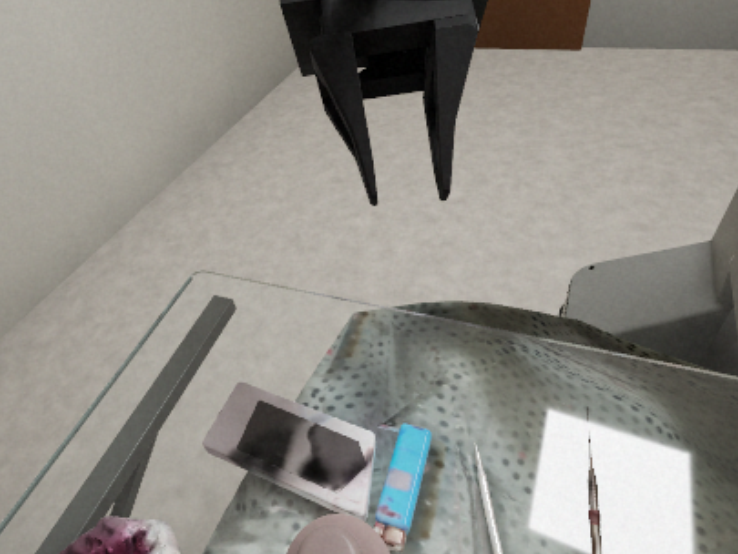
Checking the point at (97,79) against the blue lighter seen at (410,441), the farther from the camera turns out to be the point at (97,79).
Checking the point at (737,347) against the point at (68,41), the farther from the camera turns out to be the point at (68,41).
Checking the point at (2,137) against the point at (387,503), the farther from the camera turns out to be the point at (2,137).
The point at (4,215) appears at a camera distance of 1.43 m.
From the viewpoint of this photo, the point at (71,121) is 1.56 m away.
